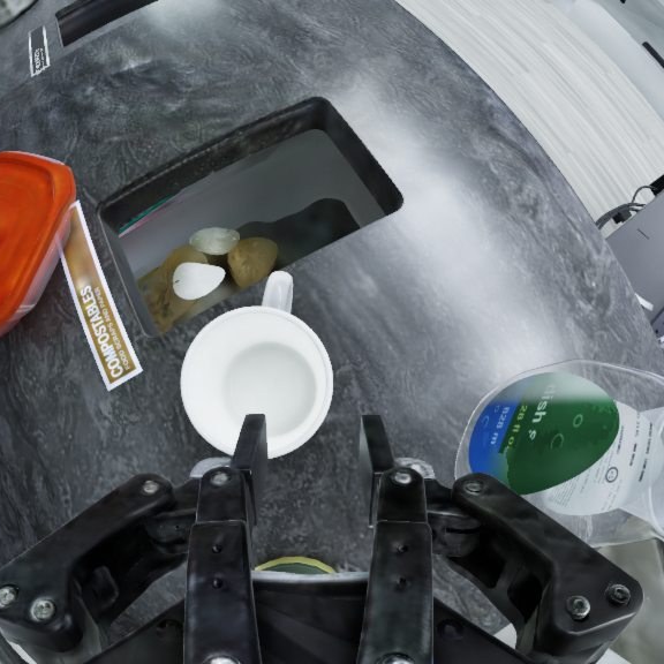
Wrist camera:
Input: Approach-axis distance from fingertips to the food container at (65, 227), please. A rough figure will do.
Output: 0.14 meters
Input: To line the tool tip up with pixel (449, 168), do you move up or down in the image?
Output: up
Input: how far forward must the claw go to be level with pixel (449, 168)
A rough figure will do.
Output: 0.22 meters
